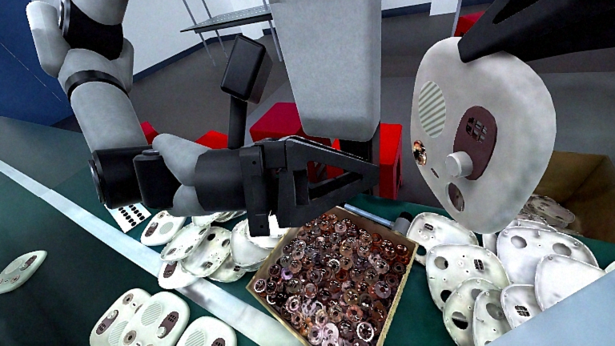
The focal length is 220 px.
Distance from camera to the surface at [523, 274]: does it exceed 20 cm? Answer: Yes
At what distance from the camera does the surface at [71, 134] appear? I need it in cm. Just the number. Answer: 125
Need to know if the surface at [183, 211] is further from the camera than the surface at [378, 162]. Answer: No
how far away is the surface at [507, 69] from the camera in this shot
I need it in cm. Just the number. Answer: 9
Figure out the depth difference between the surface at [600, 271] and the closer surface at [299, 199]
I need it in cm. Just the number. Answer: 12
Based on this photo, what's the distance between the surface at [600, 271] and the surface at [183, 211]? I need it in cm. Just the number. Answer: 51
